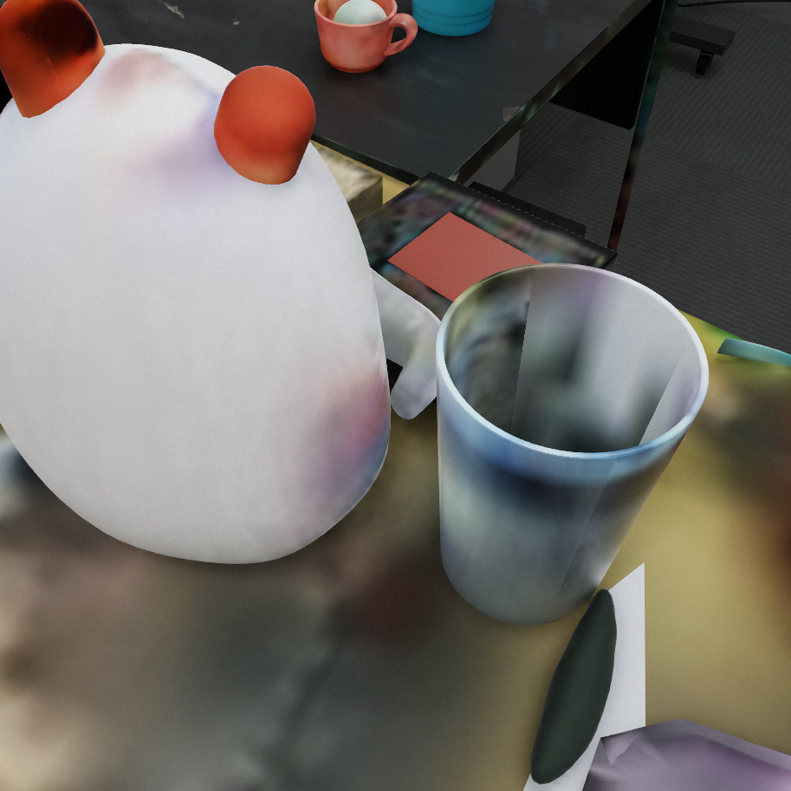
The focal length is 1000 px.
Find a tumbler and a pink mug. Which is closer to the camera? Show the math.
Tumbler: pixel (572, 383), depth ~ 38.8 cm
Pink mug: pixel (346, 38), depth ~ 69.9 cm
Compare the depths: 38.8 < 69.9
Closer: tumbler
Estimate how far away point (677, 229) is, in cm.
177.2
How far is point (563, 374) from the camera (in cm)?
38.7
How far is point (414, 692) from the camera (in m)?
0.376
